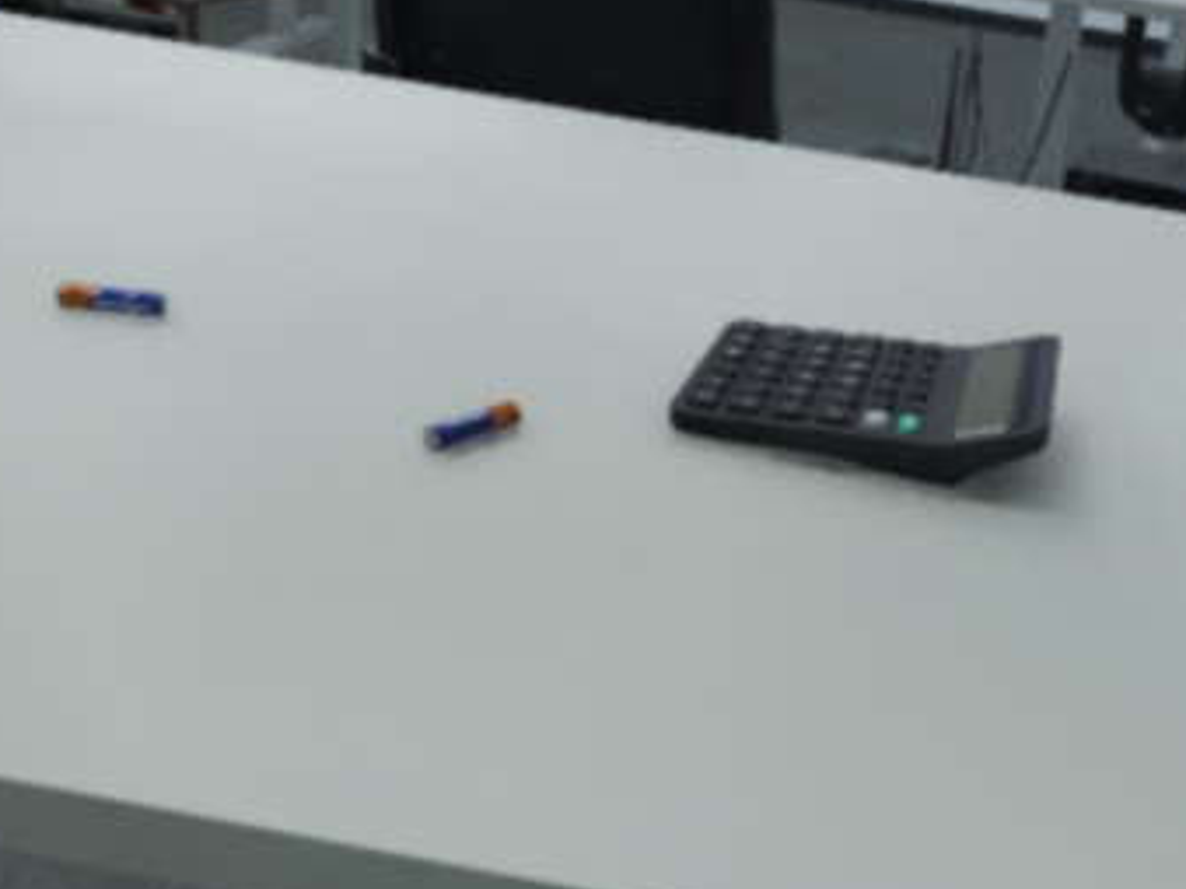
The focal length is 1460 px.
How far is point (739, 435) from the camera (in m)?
0.595
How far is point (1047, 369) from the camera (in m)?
0.624
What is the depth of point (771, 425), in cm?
59.0
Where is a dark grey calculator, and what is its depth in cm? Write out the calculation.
Position in the image: (956, 411)
Edges: (675, 394), (1053, 415)
Apparent size = sqrt((1053 - 675)**2 + (415 - 394)**2) = 379 px
True size ~ 15.4 cm
Distance = focal length * true size / apparent size = 1460 * 15.4 / 379 = 59.3 cm
